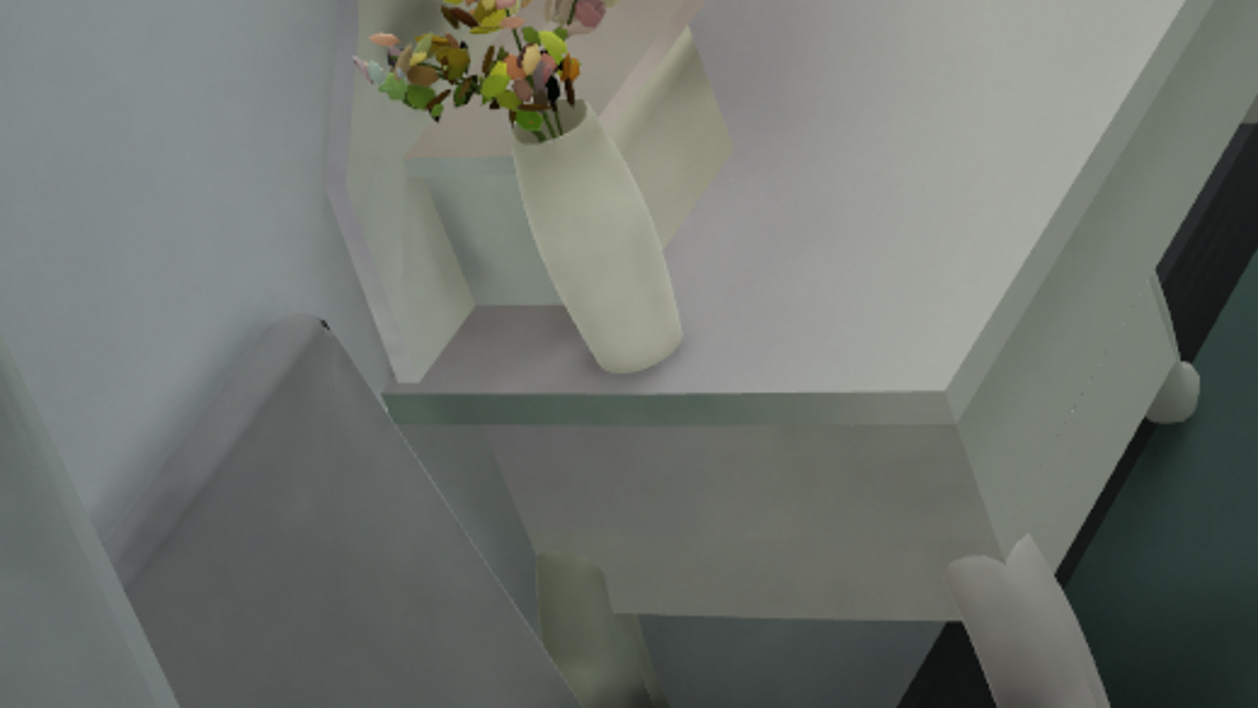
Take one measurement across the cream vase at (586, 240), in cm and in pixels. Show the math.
Actual span: about 7.9 cm
Edges: (543, 259), (649, 213)
Apparent span = sqrt((649 - 543)^2 + (259 - 213)^2) = 116 px
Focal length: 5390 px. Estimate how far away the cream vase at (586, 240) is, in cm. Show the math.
Distance from the camera = focal length * actual span / apparent span = 5390 * 7.9 / 116 = 367.1 cm
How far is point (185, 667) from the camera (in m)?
3.459
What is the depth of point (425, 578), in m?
3.680
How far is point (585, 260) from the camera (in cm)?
366.1
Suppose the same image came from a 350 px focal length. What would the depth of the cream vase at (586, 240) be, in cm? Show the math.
Distance from the camera = focal length * actual span / apparent span = 350 * 7.9 / 116 = 23.8 cm
